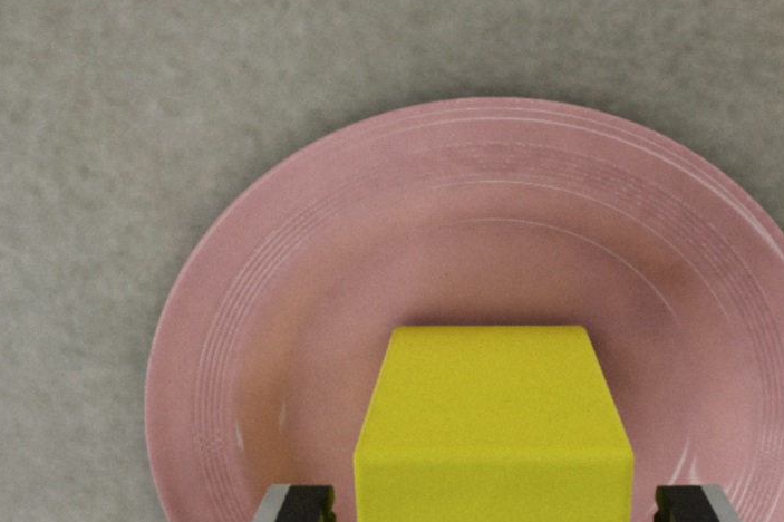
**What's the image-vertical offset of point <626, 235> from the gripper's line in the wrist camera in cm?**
5.8 centimeters up

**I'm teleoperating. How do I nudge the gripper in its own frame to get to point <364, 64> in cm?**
3.7 centimeters left, 10.6 centimeters up and 4.9 centimeters forward

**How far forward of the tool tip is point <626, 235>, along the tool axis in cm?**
approximately 3.6 centimeters

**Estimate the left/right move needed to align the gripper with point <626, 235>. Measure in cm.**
3.8 centimeters right

